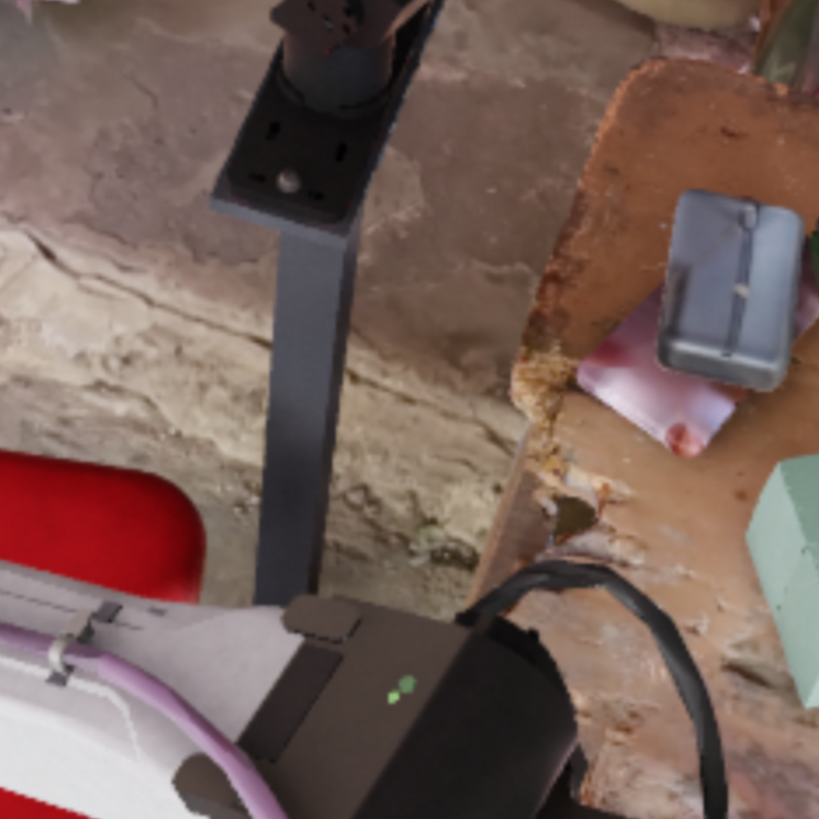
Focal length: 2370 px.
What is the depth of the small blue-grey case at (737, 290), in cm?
133.6
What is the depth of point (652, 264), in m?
1.37
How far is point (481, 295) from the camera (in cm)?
207.4
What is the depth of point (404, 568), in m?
2.05
